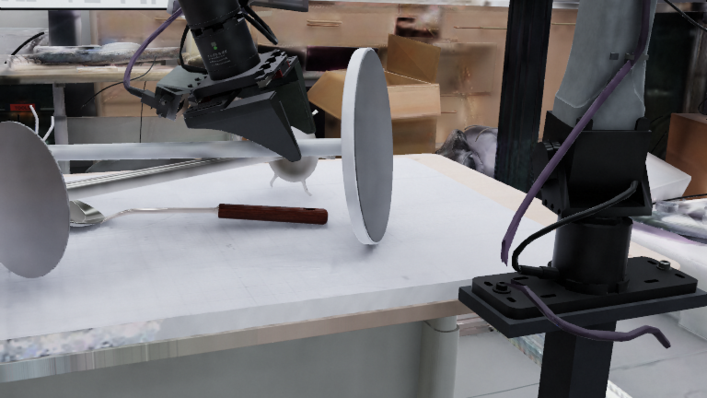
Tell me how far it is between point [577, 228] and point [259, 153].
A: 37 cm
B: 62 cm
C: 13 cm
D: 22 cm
A: 37 cm
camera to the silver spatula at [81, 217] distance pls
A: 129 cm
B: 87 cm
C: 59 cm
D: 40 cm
B: 87 cm
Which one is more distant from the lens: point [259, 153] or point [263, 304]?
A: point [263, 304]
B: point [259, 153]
B: point [259, 153]
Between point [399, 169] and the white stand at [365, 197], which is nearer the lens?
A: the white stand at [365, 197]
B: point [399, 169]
A: the white stand at [365, 197]
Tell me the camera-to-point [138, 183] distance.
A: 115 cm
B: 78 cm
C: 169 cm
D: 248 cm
B: 78 cm
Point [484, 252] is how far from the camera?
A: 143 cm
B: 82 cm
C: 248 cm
B: 82 cm
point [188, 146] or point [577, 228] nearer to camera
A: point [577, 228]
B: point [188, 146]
A: point [577, 228]
